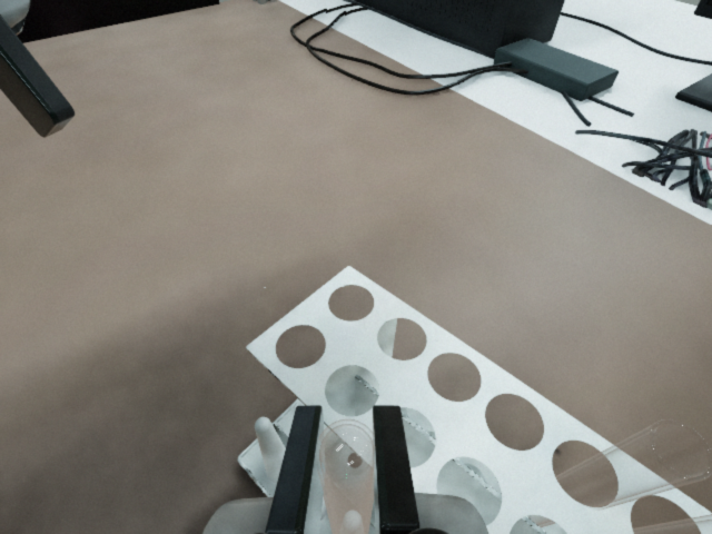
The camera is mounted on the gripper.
From the lens, the point at x=90, y=109 is about 53.9 cm away.
Relative to the camera, the point at x=408, y=372 sits at a depth of 18.0 cm.
Comparing the point at x=126, y=298 with the point at x=480, y=11, the nearer to the camera is the point at x=126, y=298.
The nearer to the camera, of the point at x=37, y=80 and the point at x=458, y=161, is the point at x=37, y=80.
The vector from the point at x=502, y=357 to the point at x=126, y=298 has a length of 29.8 cm.
The point at x=502, y=357 sits 29.4 cm from the camera.
